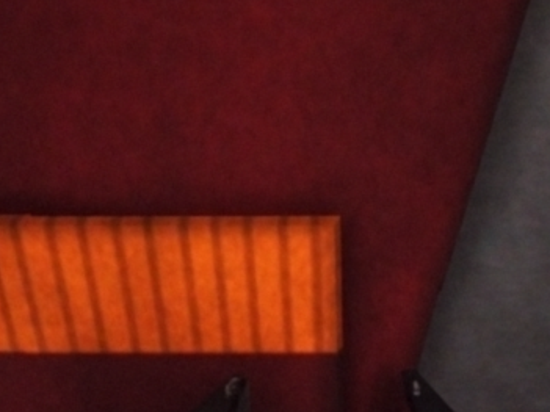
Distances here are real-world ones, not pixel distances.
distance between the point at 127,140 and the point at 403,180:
0.057 metres
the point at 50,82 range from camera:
0.133 metres
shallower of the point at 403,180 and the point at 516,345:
The point at 403,180
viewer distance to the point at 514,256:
0.144 metres
